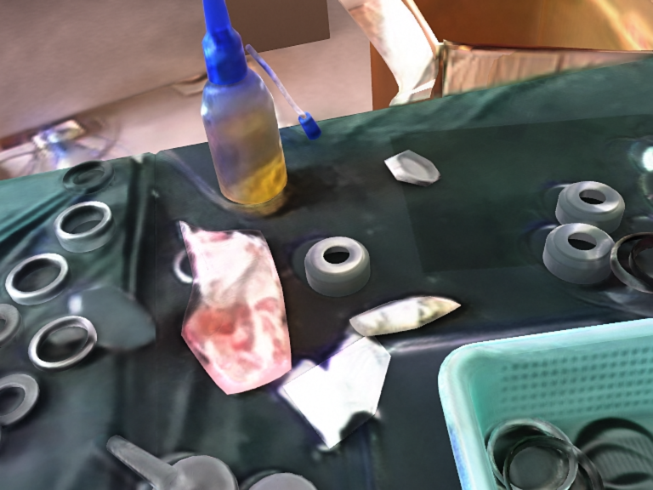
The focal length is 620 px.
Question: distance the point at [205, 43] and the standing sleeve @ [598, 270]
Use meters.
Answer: The distance is about 0.46 metres.

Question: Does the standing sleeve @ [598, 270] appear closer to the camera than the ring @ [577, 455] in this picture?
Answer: No.

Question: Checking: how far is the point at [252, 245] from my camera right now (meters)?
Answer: Looks like 0.70 metres.

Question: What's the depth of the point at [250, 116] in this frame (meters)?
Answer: It's 0.68 metres away.

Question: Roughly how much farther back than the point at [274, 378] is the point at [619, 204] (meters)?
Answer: About 0.10 metres further away.

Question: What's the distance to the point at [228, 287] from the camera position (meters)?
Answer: Approximately 0.65 metres.

